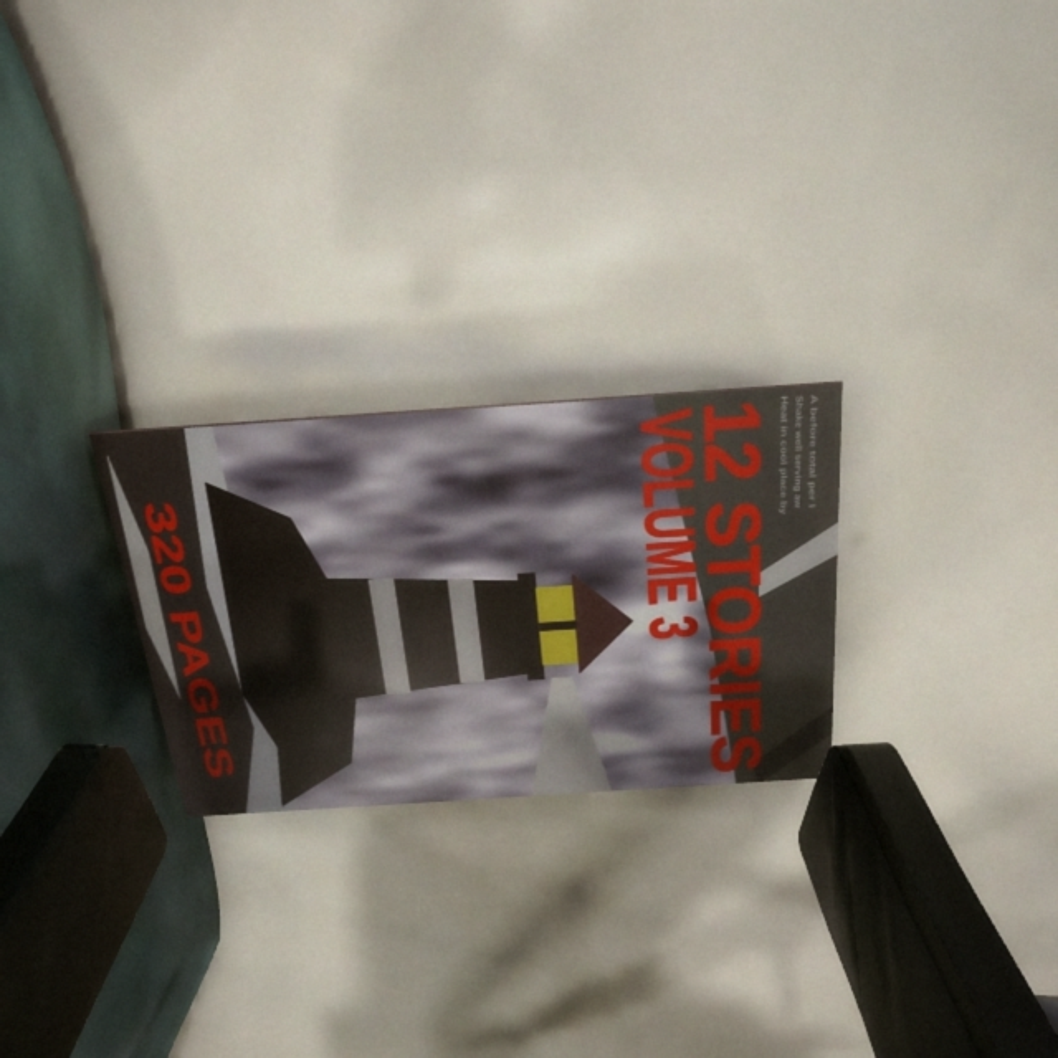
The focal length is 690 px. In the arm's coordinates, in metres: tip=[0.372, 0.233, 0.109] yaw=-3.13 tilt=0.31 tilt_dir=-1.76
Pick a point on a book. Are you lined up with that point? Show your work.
Book: at (653, 581)
Going straight down, the gripper lands at: (485, 563)
Gap right in the picture ≈ 0.040 m
Gap up in the picture ≈ -0.004 m
Picture right, in the arm's axes = (cos(yaw), sin(yaw)) = (cos(-3.13), sin(-3.13)) = (-1.000, -0.012)
Picture up, in the arm's axes = (-sin(yaw), cos(yaw)) = (0.012, -1.000)
Move = gap right * picture right + gap up * picture up = 0.040 * (-1.000, -0.012) + (-0.004) * (0.012, -1.000) = (-0.040, 0.004) m
Goal = tip + move = (0.372, 0.233) + (-0.040, 0.004) = (0.332, 0.237) m
Distance to move = sqrt((-0.040)^2 + 0.004^2) = 0.040 m
Lined up (within 0.02 m)? 0.040 >= 0.02, so no
